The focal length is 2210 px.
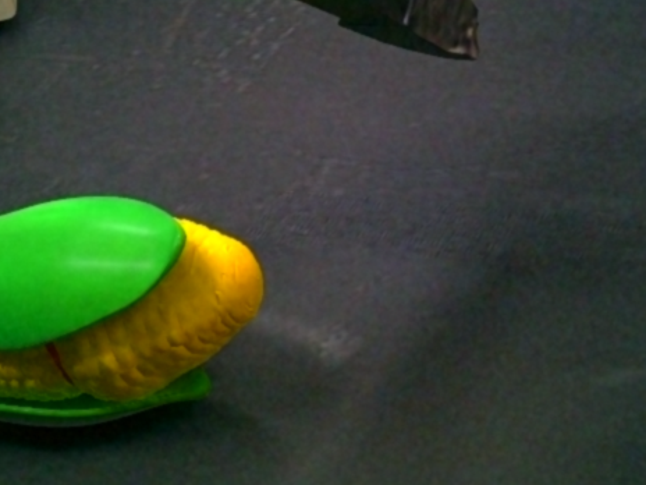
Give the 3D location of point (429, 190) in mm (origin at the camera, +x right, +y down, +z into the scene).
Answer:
(25, -12, 523)

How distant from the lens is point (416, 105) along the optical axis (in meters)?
0.557

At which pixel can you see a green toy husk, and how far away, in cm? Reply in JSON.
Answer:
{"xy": [16, 282], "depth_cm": 44.1}

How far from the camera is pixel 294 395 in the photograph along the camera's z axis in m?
0.466

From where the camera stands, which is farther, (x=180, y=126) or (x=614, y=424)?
(x=180, y=126)

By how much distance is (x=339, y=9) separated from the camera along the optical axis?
45.6cm

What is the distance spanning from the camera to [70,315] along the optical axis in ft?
1.429

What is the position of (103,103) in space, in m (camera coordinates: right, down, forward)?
(-0.058, -0.037, 0.589)

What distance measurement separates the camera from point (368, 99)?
1.851ft

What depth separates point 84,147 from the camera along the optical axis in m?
0.572

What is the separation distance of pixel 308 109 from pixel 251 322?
9.1 centimetres

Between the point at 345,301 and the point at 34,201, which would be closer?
the point at 345,301

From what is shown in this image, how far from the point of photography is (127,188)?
0.550 m

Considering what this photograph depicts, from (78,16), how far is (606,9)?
0.155 m

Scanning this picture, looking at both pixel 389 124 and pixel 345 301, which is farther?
pixel 389 124

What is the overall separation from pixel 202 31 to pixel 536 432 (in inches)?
8.33

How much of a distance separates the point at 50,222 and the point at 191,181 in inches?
4.15

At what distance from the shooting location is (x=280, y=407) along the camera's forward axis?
1.521 feet
